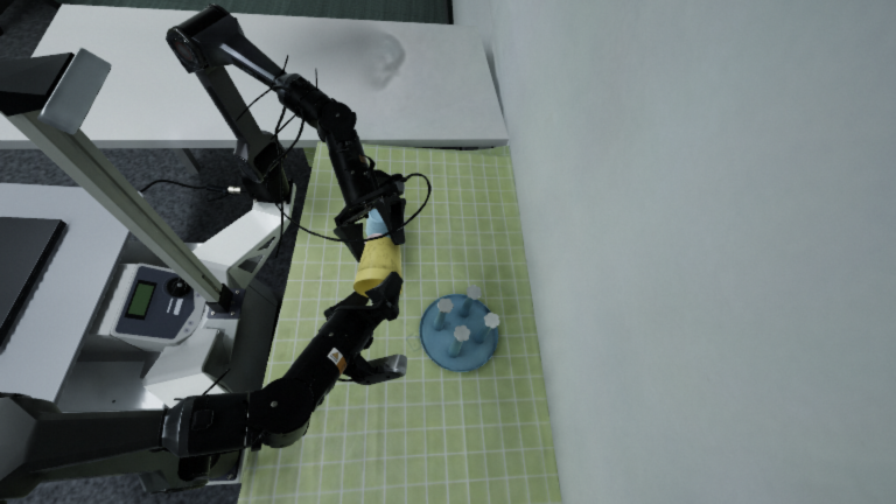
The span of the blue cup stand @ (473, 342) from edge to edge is 7 inches.
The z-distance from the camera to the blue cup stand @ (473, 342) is 35 inches.
